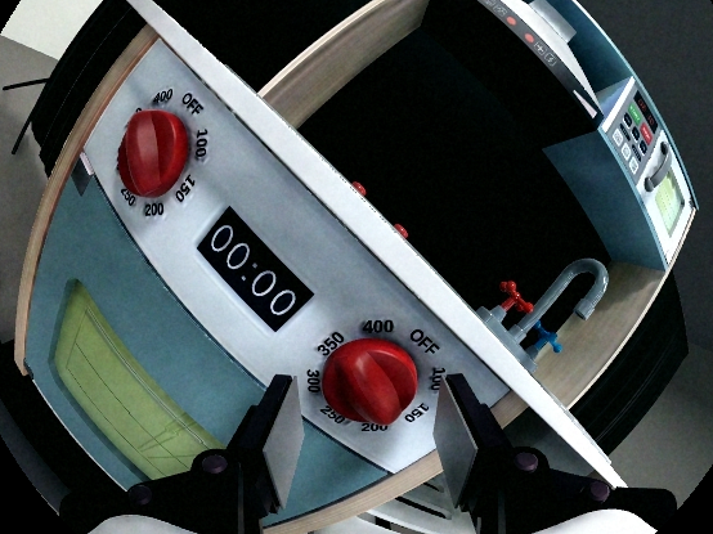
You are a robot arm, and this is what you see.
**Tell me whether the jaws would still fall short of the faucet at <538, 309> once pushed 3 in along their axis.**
Yes

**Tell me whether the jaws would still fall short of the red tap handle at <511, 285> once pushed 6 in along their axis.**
Yes

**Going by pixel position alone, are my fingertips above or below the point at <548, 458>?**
Above

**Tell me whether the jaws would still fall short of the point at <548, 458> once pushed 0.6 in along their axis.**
Yes

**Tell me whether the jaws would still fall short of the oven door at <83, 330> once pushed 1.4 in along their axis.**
No

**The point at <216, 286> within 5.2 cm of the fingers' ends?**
No

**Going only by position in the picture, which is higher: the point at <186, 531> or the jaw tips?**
The jaw tips

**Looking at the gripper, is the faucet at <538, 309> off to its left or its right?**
Right

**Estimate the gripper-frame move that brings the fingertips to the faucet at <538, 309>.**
8.5 in to the right; 1.8 in down; 8.2 in forward

